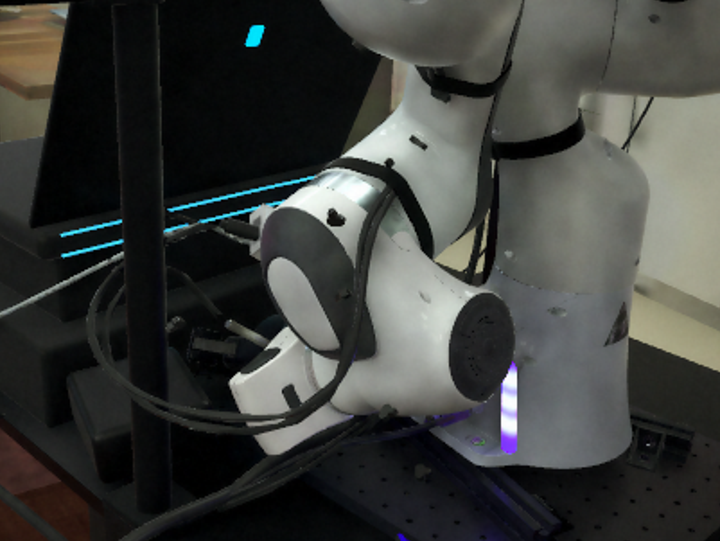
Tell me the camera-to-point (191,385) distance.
about 838 mm
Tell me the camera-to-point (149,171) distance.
about 654 mm
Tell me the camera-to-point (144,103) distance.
about 636 mm
